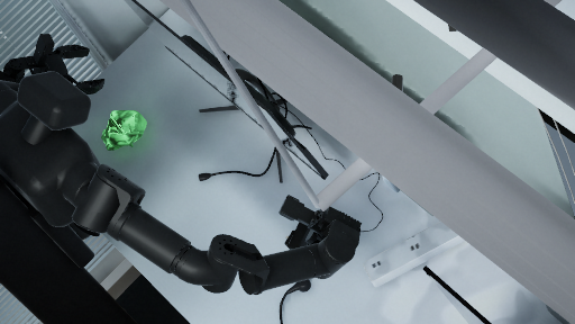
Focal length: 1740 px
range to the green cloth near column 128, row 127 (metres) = 4.47
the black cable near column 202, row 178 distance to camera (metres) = 4.40
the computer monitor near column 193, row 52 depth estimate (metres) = 4.03
